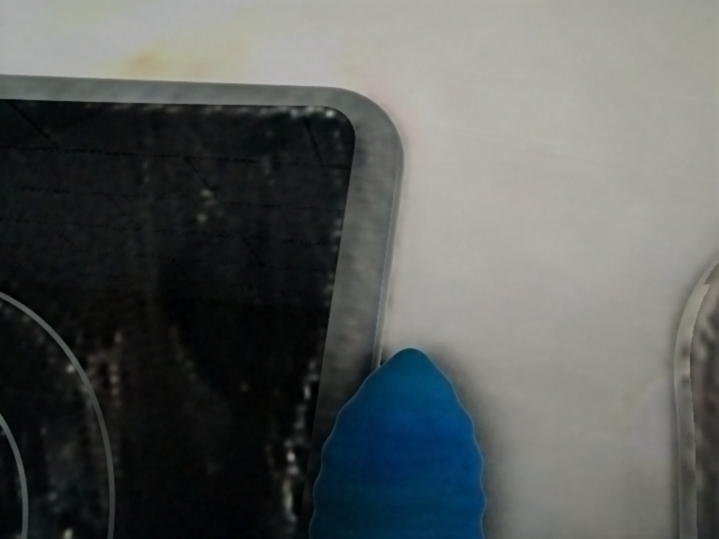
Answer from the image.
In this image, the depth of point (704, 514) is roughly 10.8 cm.
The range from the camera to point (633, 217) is 12.9 cm.
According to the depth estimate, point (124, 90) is 14.6 cm from the camera.
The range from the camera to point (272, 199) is 13.4 cm.
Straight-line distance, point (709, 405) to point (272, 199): 8.0 cm.
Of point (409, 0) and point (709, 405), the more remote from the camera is point (409, 0).
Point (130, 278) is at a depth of 13.2 cm.
